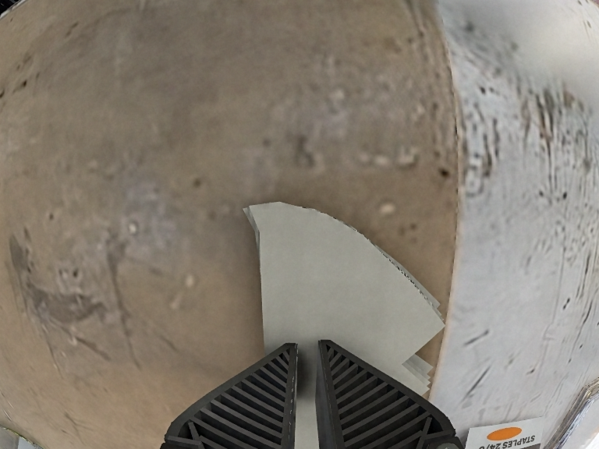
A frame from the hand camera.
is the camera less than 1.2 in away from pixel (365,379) no
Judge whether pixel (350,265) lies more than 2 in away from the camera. yes
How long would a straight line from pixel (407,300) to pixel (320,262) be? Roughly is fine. 1 in
